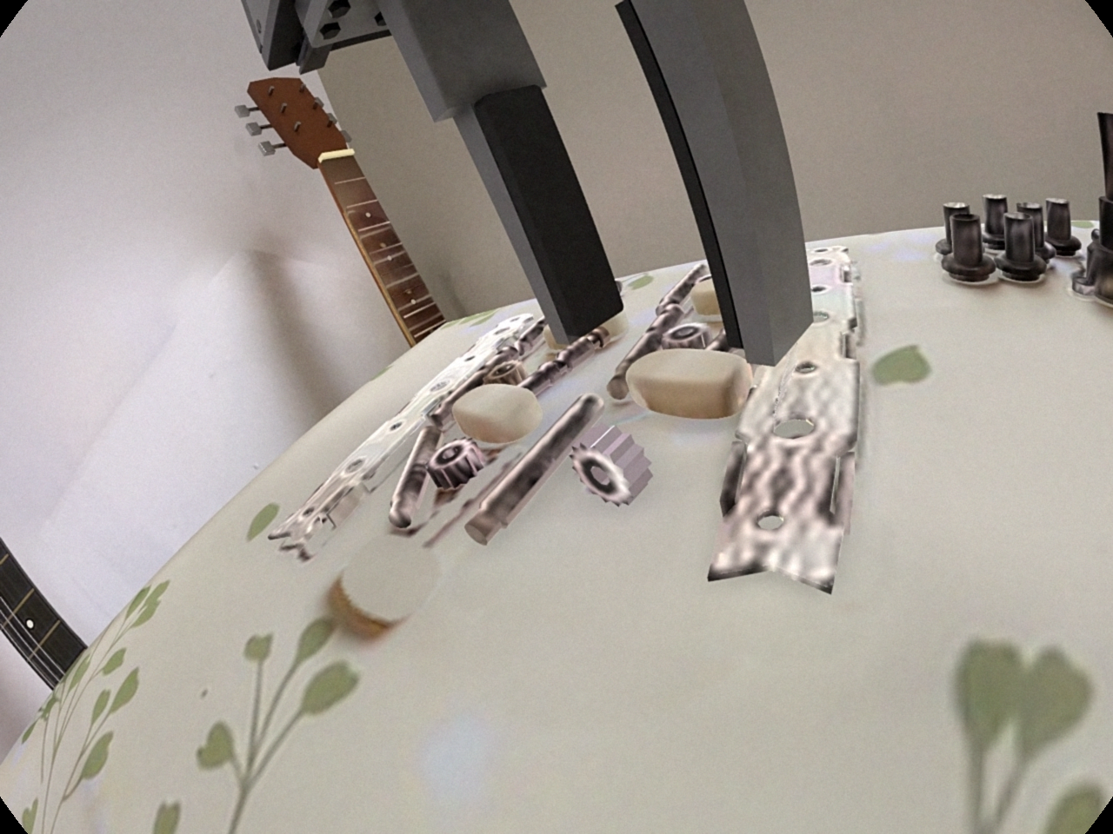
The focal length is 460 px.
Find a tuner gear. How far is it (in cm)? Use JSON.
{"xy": [627, 465], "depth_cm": 5.6}
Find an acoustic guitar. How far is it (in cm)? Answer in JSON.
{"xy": [301, 125], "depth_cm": 39.4}
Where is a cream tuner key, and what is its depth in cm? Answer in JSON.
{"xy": [679, 376], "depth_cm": 7.2}
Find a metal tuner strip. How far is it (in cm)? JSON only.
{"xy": [786, 396], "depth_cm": 6.0}
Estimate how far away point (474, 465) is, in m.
0.083
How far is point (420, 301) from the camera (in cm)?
45.8
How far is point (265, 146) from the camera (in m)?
0.372
